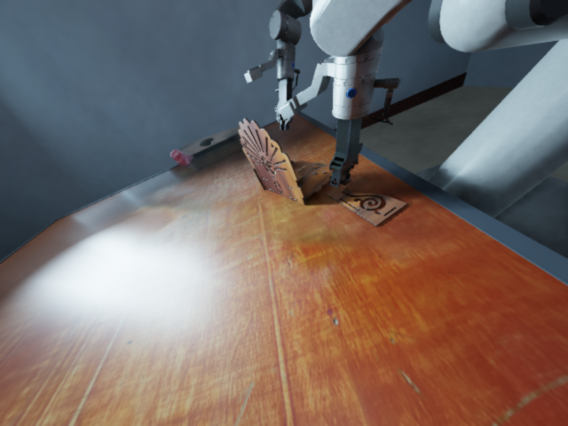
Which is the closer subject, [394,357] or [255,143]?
[394,357]

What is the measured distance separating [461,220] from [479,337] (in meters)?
0.178

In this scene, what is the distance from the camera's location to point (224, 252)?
0.420 metres

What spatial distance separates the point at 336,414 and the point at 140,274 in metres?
0.545

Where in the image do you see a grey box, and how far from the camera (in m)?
[219,148], 0.929 m

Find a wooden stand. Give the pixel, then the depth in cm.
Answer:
[283, 173], 40.7 cm

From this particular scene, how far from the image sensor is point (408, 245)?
0.927 feet

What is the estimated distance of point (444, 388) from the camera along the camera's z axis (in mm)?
171

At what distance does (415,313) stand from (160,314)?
46.1 cm

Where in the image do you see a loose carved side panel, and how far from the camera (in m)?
(391,202), 0.352 m

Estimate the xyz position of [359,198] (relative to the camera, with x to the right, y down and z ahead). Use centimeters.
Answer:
(17.8, -3.4, 39.1)

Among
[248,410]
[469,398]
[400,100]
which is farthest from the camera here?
[400,100]

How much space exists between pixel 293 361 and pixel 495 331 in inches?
9.33

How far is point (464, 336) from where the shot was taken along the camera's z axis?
0.191m

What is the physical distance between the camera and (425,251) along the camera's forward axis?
0.267 m

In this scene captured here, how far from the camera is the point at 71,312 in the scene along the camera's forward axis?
0.453 metres

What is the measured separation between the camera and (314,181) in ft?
1.585

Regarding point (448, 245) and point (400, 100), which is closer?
point (448, 245)

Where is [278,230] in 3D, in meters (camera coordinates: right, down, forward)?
(-0.014, 0.043, 0.412)

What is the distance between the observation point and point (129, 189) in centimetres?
122.1
